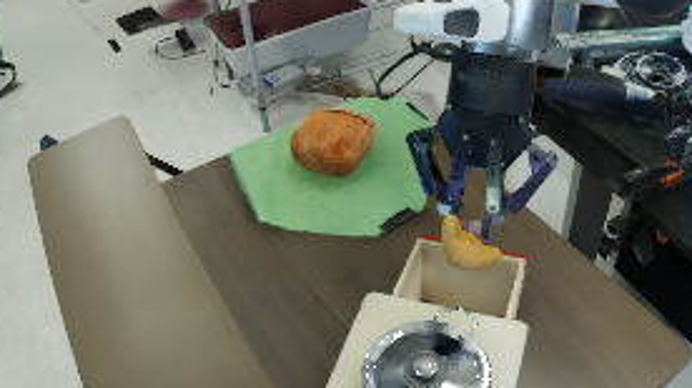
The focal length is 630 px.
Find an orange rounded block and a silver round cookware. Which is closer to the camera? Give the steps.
Orange rounded block: at (329, 131), depth ≈ 82.3 cm
Silver round cookware: at (450, 361), depth ≈ 47.6 cm
Depths: 47.6 < 82.3
Answer: silver round cookware
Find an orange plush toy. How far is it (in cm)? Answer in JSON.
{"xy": [460, 241], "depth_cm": 54.0}
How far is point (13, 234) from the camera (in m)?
1.745
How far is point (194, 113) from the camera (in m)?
2.184
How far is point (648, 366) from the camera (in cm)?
62.2
